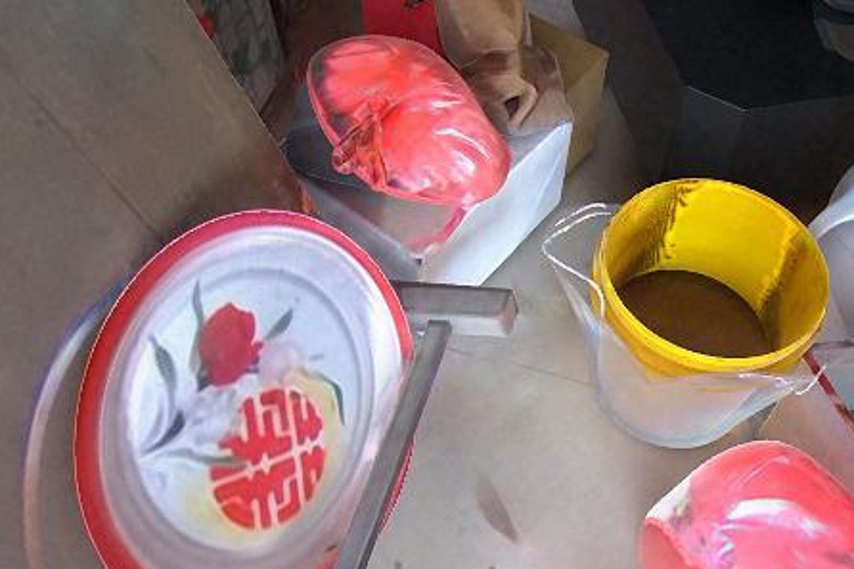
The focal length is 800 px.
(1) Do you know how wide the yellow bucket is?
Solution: 11.6 inches
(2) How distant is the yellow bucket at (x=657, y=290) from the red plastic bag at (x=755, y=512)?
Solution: 15.9 inches
